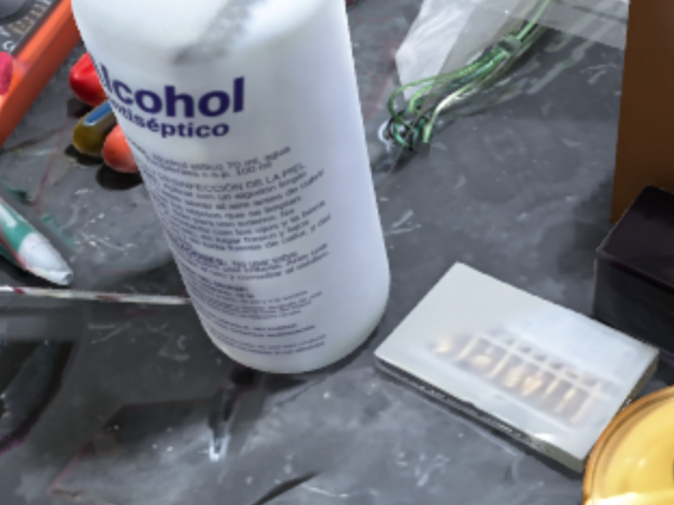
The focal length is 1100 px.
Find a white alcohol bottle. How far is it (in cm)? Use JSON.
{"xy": [212, 7], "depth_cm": 32.4}
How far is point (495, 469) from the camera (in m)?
0.433
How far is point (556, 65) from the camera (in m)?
0.579
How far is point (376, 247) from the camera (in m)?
0.450
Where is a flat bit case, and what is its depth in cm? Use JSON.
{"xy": [545, 367], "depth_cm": 44.7}
